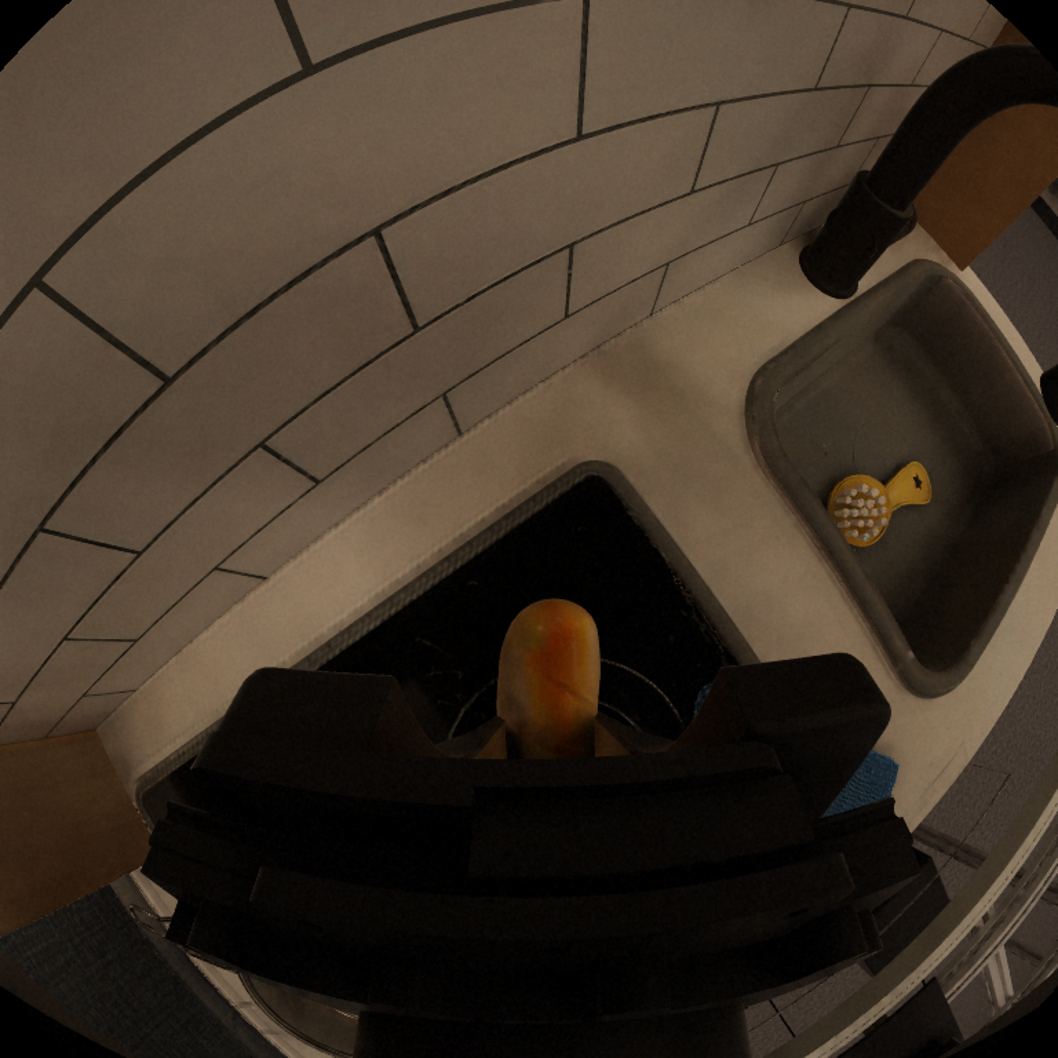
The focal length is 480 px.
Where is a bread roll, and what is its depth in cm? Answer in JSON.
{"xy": [529, 685], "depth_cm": 13.8}
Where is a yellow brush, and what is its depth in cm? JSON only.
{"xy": [867, 503], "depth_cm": 21.9}
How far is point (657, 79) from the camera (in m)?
0.071
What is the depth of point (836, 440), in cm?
25.0
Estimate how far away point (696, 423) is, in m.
0.184
